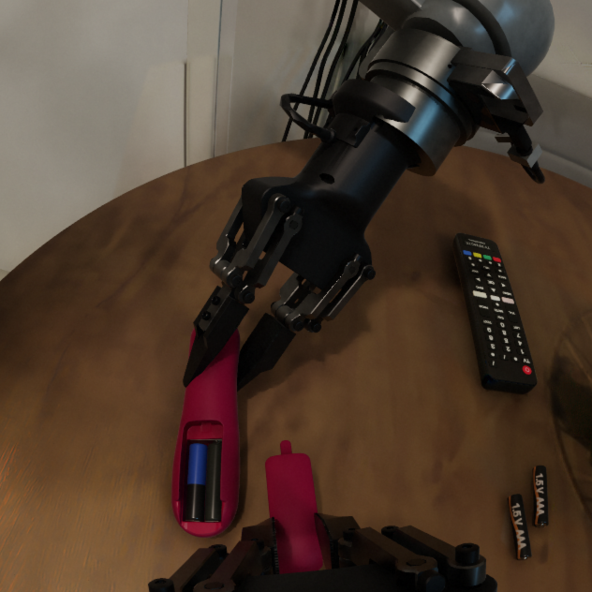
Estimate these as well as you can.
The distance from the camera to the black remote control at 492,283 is 405mm.
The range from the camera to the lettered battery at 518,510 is 268mm.
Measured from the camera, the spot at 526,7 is 223mm away.
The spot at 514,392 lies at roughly 342mm from the camera.
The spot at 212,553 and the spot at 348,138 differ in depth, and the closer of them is the spot at 212,553.
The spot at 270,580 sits 119mm from the camera.
